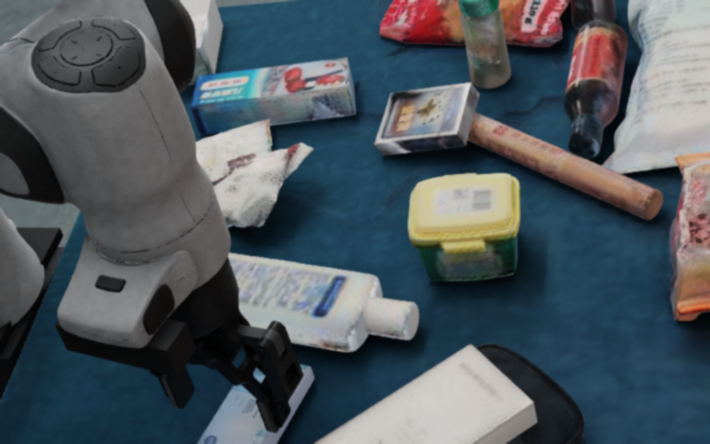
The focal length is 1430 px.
In this image, the depth of point <167, 83> is roughly 87.5 cm.
The camera is separated from the long brown cylinder at <584, 180> by 122.3 cm.
The long rectangular box at <236, 90> has a depth from the camera of 140.1 cm.
